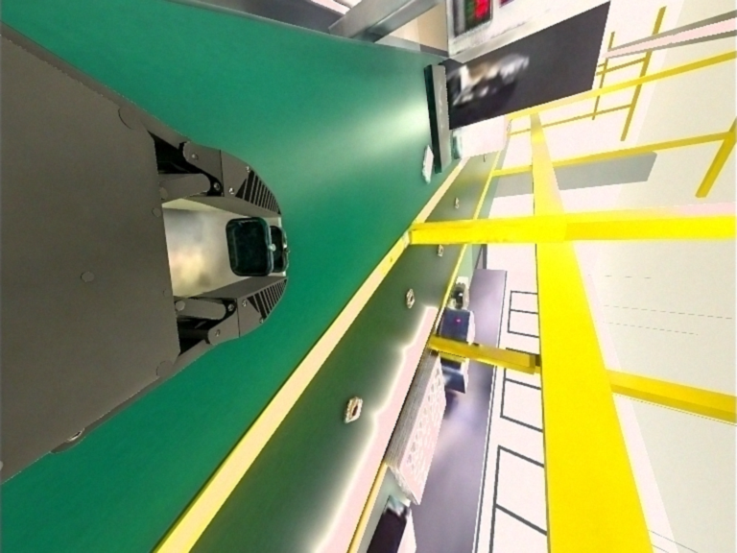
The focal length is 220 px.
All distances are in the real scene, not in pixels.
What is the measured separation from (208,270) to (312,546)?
0.459 metres

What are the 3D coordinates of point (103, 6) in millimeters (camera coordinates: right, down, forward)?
(-167, -170, 136)

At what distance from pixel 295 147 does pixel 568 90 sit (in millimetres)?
738

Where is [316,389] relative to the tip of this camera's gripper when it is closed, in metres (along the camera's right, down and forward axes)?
(0.001, 0.192, 0.146)

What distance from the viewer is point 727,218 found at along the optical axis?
0.934ft

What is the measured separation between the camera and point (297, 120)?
10.18 inches

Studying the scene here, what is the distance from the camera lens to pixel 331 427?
35.9cm

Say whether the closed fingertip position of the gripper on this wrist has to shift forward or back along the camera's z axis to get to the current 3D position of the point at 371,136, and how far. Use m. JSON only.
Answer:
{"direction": "forward", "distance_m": 0.212}

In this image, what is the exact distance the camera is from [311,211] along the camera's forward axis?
28.7 centimetres

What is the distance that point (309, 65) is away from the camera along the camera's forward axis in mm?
268

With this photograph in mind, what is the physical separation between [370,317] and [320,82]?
377mm

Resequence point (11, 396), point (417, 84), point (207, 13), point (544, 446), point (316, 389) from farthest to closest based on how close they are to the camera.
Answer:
point (417, 84)
point (544, 446)
point (316, 389)
point (207, 13)
point (11, 396)

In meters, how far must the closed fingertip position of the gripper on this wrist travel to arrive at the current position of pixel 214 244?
0.061

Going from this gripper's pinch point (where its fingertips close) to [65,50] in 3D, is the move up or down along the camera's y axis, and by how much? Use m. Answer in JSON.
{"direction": "up", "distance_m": 0.108}

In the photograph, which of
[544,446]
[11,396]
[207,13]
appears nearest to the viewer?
[11,396]

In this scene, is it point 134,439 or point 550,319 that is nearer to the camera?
point 134,439

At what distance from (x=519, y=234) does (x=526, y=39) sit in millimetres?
528

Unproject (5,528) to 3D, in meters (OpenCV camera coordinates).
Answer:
(-0.204, 0.141, 0.121)

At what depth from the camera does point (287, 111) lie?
0.247m

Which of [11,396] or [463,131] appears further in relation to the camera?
[463,131]

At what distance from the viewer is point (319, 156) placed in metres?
0.291

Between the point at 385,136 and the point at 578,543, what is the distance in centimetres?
76.1

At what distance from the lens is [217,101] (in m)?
0.190

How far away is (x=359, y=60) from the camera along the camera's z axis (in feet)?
1.134

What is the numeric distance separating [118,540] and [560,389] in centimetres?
72.8

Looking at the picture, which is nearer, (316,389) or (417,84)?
(316,389)

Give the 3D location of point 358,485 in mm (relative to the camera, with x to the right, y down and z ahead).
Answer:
(-21, 428, 445)
